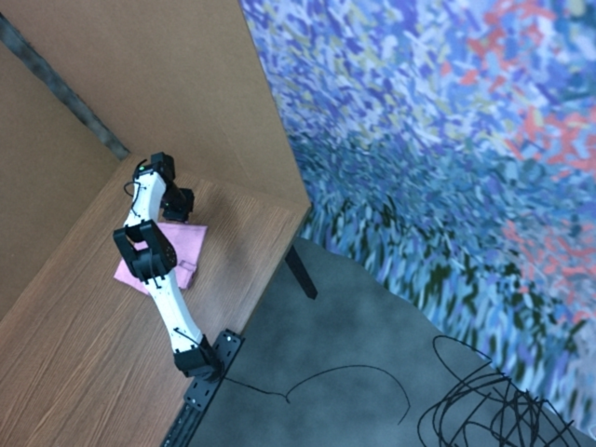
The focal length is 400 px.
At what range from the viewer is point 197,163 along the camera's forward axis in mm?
1353

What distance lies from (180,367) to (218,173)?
0.647m

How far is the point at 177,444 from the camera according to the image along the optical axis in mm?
1018

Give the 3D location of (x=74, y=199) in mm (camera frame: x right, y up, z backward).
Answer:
(-788, 84, -1414)

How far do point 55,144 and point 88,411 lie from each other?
2.684 feet

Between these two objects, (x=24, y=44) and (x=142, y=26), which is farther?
(x=24, y=44)

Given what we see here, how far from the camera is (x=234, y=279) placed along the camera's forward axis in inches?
47.76

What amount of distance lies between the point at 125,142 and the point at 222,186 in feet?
1.369

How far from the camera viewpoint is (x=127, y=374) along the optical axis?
1145 millimetres

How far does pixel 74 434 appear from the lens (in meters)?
1.098

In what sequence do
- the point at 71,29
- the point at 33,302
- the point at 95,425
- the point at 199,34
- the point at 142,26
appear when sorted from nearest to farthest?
the point at 199,34 < the point at 142,26 < the point at 71,29 < the point at 95,425 < the point at 33,302

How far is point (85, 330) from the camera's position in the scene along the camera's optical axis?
1239mm

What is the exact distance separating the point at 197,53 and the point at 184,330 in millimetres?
614

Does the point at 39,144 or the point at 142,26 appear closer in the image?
the point at 142,26

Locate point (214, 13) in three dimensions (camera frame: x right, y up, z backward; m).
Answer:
(-0.149, 0.374, -0.716)

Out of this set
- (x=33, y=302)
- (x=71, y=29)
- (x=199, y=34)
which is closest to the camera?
(x=199, y=34)

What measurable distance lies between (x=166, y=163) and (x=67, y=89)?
447 millimetres

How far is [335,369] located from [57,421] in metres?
1.039

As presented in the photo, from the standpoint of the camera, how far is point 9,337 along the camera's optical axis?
50.49 inches

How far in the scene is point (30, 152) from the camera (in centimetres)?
122.8

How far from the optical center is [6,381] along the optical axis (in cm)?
121.4

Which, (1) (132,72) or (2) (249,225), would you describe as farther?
(2) (249,225)

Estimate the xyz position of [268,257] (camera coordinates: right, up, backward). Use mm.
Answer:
(-89, -104, -1224)
